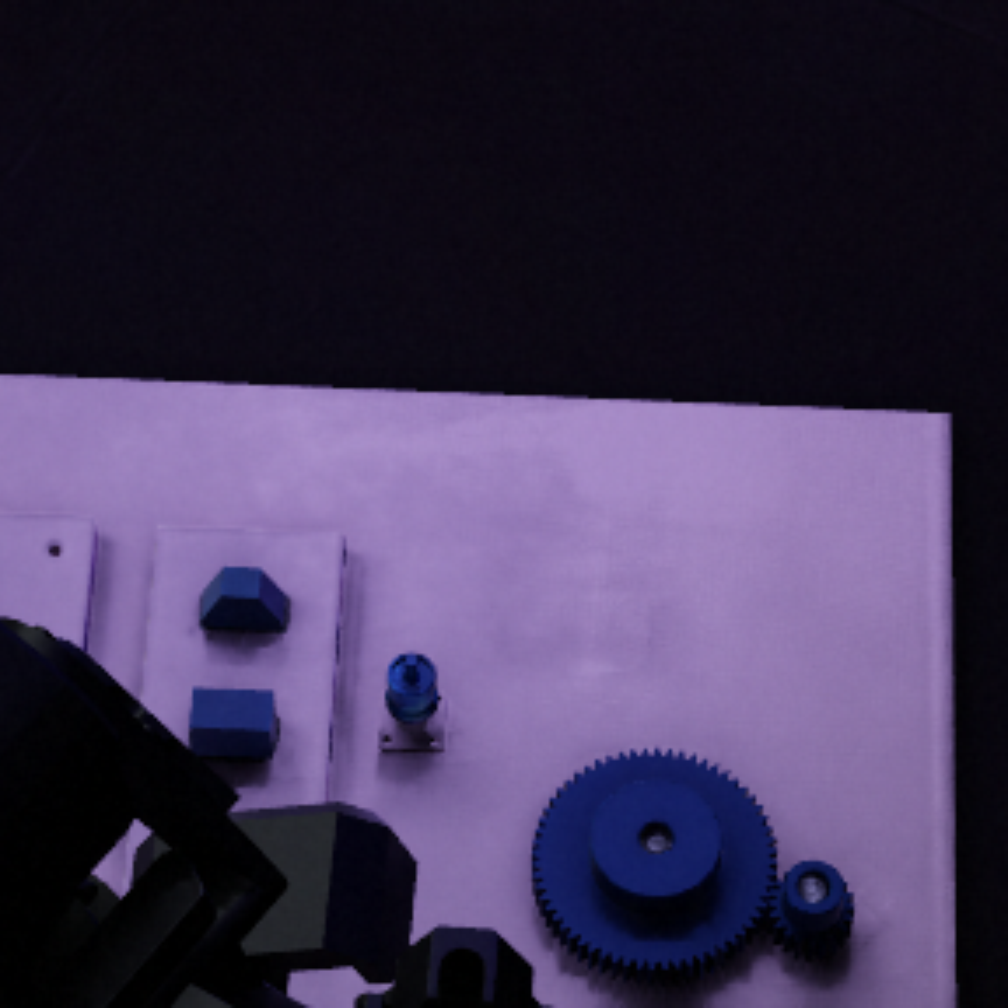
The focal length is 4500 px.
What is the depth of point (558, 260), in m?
1.248
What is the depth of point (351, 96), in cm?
127.5
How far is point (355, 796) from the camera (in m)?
1.154
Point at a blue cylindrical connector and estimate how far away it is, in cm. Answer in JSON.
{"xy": [414, 701], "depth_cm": 114.2}
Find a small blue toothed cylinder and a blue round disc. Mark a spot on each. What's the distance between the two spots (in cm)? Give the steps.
Small blue toothed cylinder: at (782, 922), depth ~ 112.7 cm
Blue round disc: at (603, 855), depth ~ 112.4 cm
Offset in the image plane ~ 4.8 cm
Depth offset = 112.7 - 112.4 = 0.3 cm
Total distance = sqrt(offset in the image plane**2 + depth offset**2) = sqrt(4.8**2 + 0.3**2) = 4.8 cm
